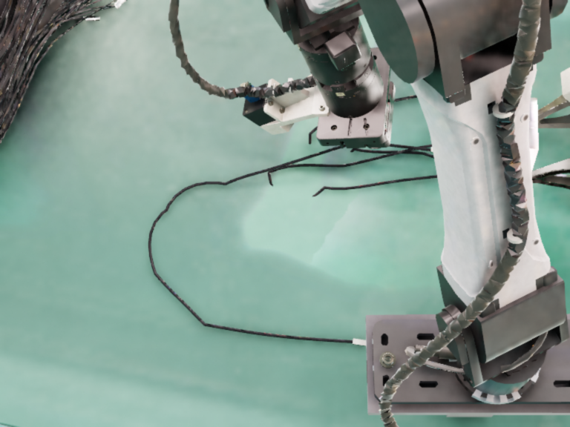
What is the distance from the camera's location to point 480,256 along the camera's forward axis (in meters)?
0.580

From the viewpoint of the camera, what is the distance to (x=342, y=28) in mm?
748

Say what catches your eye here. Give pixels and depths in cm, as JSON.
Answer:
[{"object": "single black cable", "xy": [335, 340], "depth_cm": 93.5}]

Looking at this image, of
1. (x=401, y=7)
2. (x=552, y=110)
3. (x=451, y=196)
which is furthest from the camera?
(x=552, y=110)

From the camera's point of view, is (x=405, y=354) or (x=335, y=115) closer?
(x=405, y=354)

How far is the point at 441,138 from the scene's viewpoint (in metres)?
0.536

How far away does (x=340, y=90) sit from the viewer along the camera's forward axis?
79.6cm

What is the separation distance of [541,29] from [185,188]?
0.590m

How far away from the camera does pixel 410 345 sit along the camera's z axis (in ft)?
2.481

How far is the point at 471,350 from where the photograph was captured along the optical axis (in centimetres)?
64.6

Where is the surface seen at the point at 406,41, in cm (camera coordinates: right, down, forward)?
(6.2, -8.8, 46.0)

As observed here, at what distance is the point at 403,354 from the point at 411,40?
36.8 cm

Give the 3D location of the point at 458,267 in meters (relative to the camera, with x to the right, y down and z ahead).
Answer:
(0.118, 0.037, 0.612)

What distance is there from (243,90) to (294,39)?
0.138 metres

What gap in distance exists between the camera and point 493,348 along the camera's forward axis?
2.073ft

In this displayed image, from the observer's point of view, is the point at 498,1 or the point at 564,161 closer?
the point at 498,1

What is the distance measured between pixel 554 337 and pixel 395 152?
0.376 metres

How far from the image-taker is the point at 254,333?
3.092 ft
